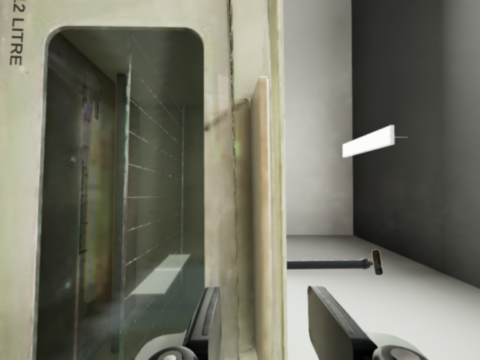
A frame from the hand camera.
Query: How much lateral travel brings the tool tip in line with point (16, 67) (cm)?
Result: 13.3 cm left
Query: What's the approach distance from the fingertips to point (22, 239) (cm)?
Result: 2.4 cm
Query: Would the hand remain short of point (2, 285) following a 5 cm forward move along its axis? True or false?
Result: False
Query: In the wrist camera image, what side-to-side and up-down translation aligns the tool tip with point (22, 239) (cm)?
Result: 12.4 cm left / 2.4 cm up
